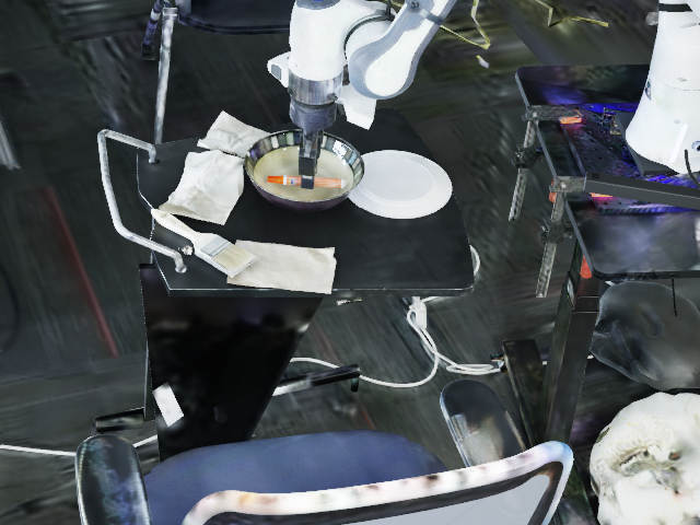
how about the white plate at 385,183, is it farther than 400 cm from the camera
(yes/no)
no
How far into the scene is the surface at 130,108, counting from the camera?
414 cm
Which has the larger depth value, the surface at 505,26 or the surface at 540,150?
the surface at 505,26
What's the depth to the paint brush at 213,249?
259 cm
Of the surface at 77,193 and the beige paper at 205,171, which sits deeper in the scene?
the surface at 77,193
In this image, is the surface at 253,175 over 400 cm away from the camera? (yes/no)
no
